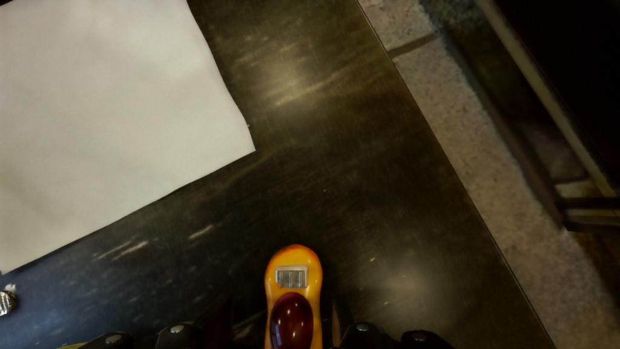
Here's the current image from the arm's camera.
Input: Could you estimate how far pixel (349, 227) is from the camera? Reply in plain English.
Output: 15.4 cm or so.
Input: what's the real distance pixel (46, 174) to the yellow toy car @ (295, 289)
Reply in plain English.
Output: Best guess: 16.8 cm.
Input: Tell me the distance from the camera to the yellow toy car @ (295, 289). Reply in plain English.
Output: 13.7 cm from the camera.
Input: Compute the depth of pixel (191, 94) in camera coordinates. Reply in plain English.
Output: It's about 16.4 cm away.
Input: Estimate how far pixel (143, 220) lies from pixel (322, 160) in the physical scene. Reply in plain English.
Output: About 11.5 cm.
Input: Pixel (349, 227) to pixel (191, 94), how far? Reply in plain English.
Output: roughly 12.9 cm
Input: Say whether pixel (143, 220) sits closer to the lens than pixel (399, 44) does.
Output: Yes
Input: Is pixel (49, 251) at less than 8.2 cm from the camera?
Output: No
